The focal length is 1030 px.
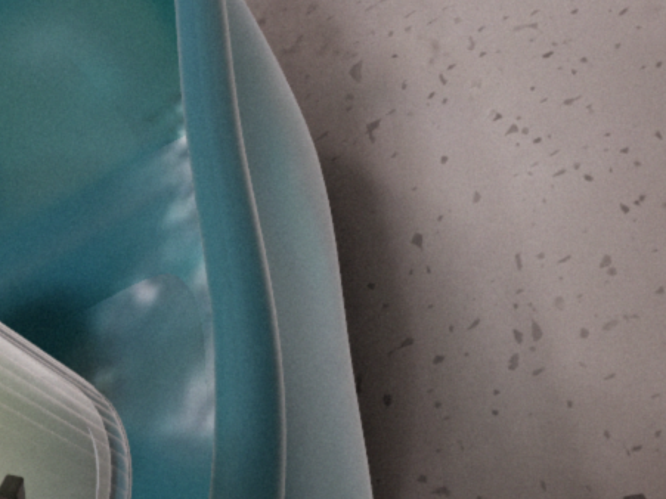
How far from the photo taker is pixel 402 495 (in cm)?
18.5

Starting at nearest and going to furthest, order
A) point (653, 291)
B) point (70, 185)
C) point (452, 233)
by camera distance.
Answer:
point (653, 291)
point (452, 233)
point (70, 185)

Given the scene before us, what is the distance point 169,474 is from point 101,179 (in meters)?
0.086

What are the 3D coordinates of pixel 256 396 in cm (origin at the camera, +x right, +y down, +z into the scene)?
(-0.8, 1.6, 10.9)

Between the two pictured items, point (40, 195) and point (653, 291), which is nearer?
point (653, 291)

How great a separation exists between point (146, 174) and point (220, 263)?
0.473 ft

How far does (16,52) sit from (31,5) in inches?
0.53

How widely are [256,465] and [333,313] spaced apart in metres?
0.071

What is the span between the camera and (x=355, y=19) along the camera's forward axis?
25.4 centimetres

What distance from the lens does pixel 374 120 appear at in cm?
23.4

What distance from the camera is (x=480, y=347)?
0.192m

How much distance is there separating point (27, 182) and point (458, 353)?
13.0 cm

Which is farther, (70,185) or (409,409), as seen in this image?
(70,185)

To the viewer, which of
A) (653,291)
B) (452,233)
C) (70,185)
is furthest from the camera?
(70,185)

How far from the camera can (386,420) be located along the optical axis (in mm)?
194

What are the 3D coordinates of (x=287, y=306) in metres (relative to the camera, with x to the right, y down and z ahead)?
(-0.006, 0.008, 0.144)

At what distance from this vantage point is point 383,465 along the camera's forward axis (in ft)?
0.624

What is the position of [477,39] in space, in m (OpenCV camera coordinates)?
(0.032, -0.047, 0.230)

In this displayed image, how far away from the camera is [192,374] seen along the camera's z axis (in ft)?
0.721

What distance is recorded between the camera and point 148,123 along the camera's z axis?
0.254 meters

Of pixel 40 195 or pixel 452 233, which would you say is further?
pixel 40 195

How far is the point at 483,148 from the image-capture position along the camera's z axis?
0.214m
